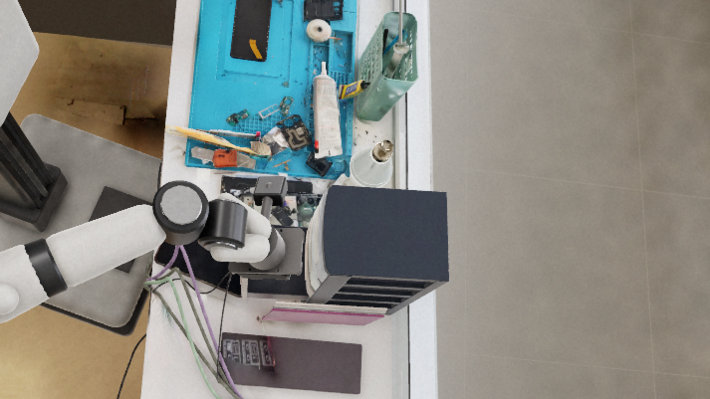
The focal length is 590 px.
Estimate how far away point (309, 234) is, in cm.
91.0
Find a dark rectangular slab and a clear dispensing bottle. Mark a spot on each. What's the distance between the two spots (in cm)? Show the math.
Dark rectangular slab: at (335, 374), depth ~ 98.9 cm
Clear dispensing bottle: at (375, 175), depth ~ 105.8 cm
Difference in the image plane ~ 35.6 cm
Depth difference = 105.8 - 98.9 = 6.9 cm
Straight-line distance = sqrt(difference in the image plane**2 + depth difference**2) = sqrt(35.6**2 + 6.9**2) = 36.3 cm
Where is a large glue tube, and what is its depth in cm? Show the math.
Location: (324, 93)
Edge pixels: (326, 74), (328, 157)
Apparent size = sqrt((328 - 326)**2 + (157 - 74)**2) = 83 px
Physical size ~ 15.1 cm
Distance = focal length * physical size / apparent size = 590 * 15.1 / 83 = 107.3 cm
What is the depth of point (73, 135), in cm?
158.4
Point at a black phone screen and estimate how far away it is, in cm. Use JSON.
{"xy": [248, 24], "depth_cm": 113.9}
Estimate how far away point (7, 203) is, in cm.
143.9
